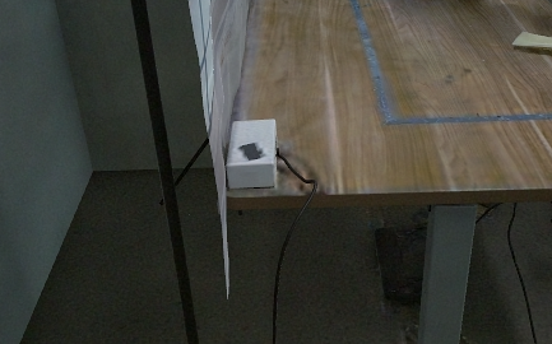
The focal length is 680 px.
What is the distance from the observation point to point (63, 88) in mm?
2432

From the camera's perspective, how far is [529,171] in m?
1.04

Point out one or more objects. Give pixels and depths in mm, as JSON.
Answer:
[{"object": "white box", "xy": [246, 163], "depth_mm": 1010}, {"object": "cream rectangular sheet", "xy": [543, 42], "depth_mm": 1426}]

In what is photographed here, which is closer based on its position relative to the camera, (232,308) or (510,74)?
(510,74)

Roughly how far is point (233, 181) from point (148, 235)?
4.670ft

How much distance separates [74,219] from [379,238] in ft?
3.63

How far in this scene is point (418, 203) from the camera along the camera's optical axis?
101.7 cm

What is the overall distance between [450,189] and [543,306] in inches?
46.57

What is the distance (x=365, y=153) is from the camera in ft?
3.63

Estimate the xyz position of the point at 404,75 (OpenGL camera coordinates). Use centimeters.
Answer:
(25.6, 19.2, -134.6)

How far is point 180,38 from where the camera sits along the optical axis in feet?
8.03

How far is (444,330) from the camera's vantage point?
120.3 cm

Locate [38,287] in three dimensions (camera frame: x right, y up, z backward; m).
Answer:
(-0.748, -0.364, -2.138)

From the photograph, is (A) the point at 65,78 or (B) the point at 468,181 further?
(A) the point at 65,78

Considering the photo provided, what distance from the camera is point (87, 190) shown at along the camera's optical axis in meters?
2.64

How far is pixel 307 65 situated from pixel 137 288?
1074mm

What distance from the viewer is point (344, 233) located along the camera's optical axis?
7.653 feet

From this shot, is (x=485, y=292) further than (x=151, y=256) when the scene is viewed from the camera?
No
